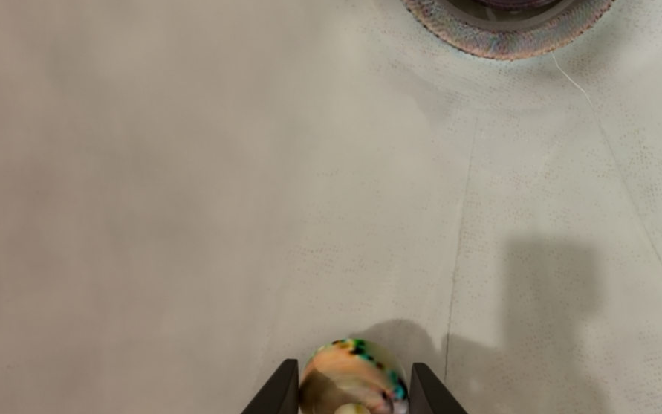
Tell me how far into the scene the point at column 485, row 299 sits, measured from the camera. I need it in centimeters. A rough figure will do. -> 15
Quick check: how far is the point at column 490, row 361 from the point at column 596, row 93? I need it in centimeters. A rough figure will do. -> 11
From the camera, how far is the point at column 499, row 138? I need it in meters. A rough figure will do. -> 0.16
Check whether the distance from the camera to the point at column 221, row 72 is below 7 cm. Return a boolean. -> false
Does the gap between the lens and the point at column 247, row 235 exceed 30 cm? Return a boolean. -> false
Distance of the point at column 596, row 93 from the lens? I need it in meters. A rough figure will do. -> 0.16
